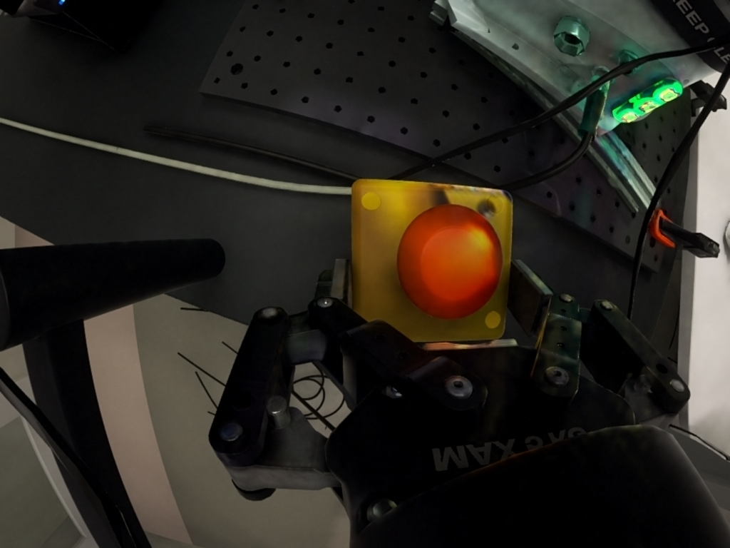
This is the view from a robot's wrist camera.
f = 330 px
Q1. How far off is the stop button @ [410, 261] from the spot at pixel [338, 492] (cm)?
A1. 7.1 cm

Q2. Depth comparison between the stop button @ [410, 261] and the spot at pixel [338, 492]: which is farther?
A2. The stop button @ [410, 261]

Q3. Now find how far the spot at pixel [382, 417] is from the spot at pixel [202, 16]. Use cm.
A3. 34.1 cm

